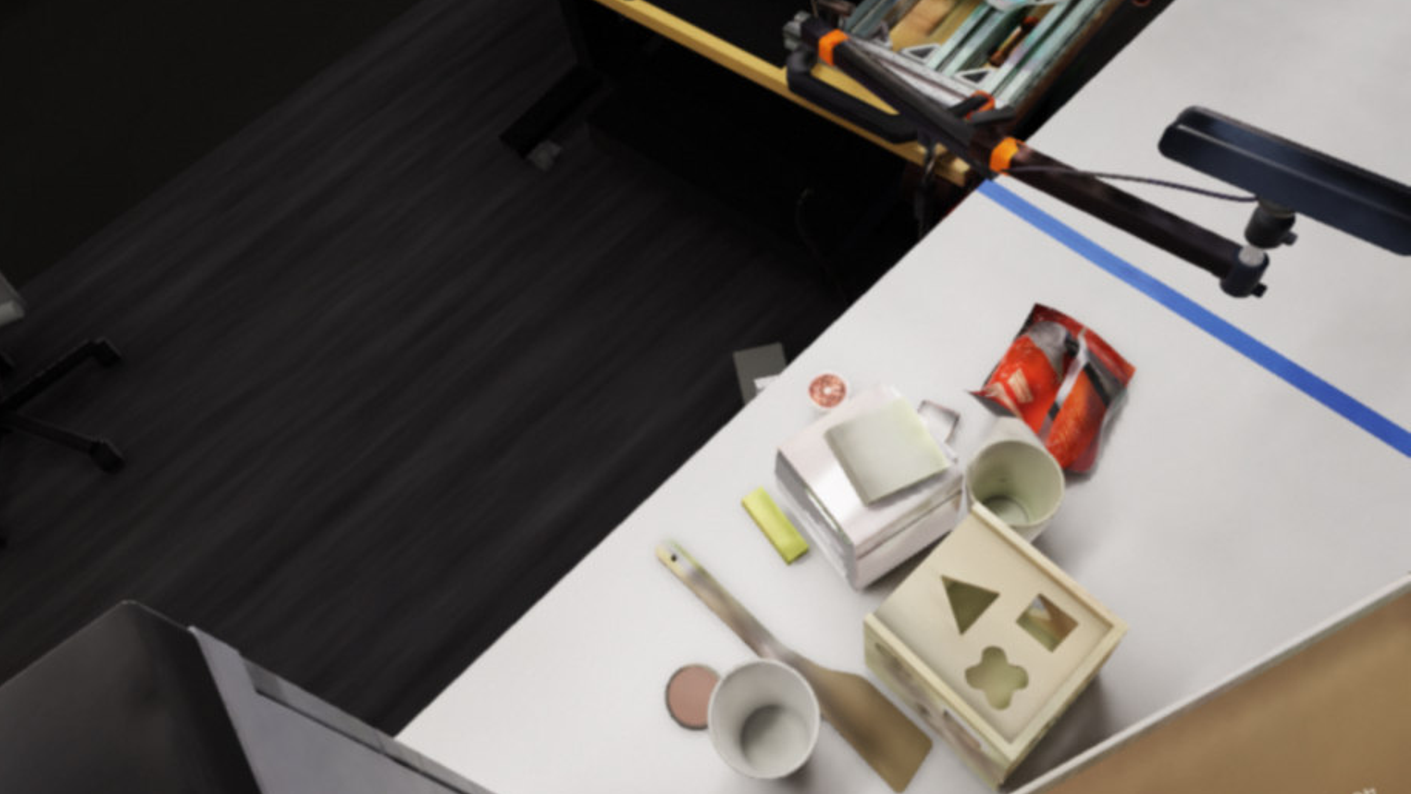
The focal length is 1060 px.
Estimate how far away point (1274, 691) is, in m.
0.765
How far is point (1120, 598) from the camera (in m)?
0.953
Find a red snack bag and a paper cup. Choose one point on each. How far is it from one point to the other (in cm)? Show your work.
Red snack bag: pixel (1043, 392), depth: about 100.2 cm
Paper cup: pixel (776, 739), depth: about 93.4 cm
Difference across the image: about 39.6 cm
Depth difference = 100.2 - 93.4 = 6.8 cm
Straight-line distance = sqrt(difference across the image^2 + depth difference^2) = sqrt(39.6^2 + 6.8^2) = 40.2 cm
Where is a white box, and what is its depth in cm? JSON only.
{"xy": [899, 526], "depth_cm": 91.4}
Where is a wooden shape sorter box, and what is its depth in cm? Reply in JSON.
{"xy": [973, 746], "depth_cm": 84.3}
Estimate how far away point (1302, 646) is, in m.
0.776
